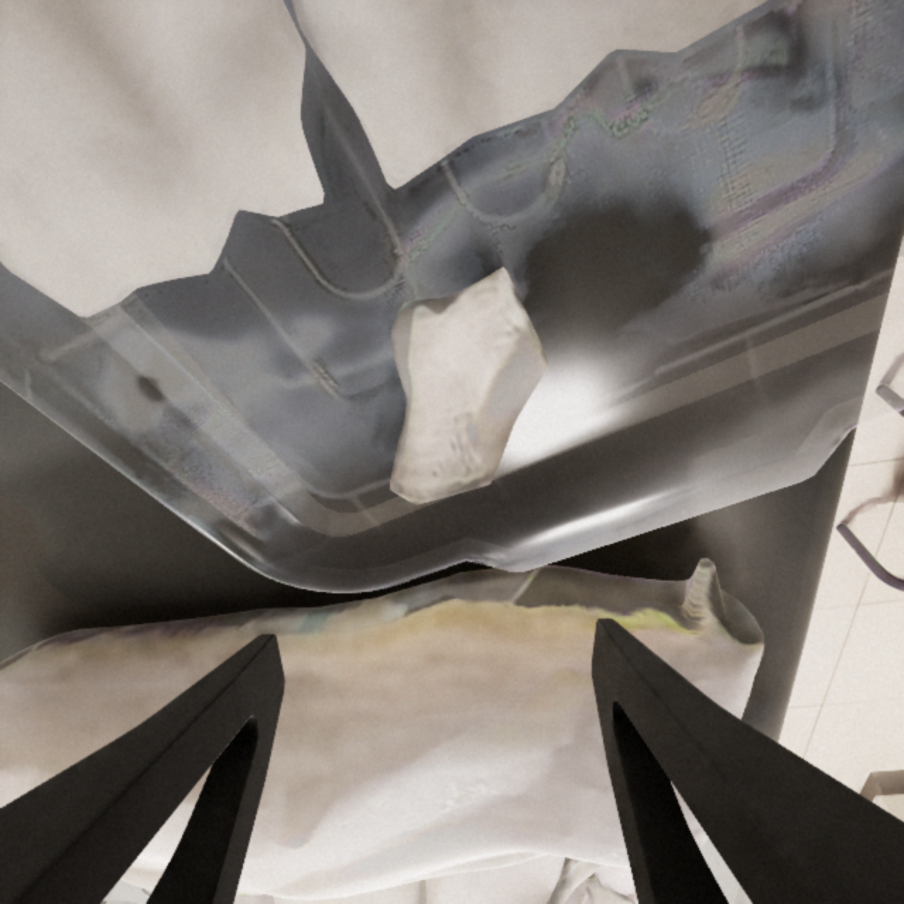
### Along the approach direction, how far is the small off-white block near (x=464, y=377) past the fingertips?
Approximately 2.6 inches

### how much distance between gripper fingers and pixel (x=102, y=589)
Approximately 8.7 inches

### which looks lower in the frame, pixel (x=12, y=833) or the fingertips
Pixel (x=12, y=833)

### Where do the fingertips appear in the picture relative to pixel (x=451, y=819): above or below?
Above

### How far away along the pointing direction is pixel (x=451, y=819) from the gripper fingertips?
Approximately 1.0 inches

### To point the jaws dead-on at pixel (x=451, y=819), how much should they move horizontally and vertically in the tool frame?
0.1 inches right, 3.8 inches down

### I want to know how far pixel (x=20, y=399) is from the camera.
Approximately 7.9 inches

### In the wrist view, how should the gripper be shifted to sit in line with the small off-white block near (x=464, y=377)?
0.2 inches right, 1.4 inches up

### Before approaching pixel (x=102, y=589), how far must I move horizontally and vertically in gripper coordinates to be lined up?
6.4 inches left, 3.4 inches down

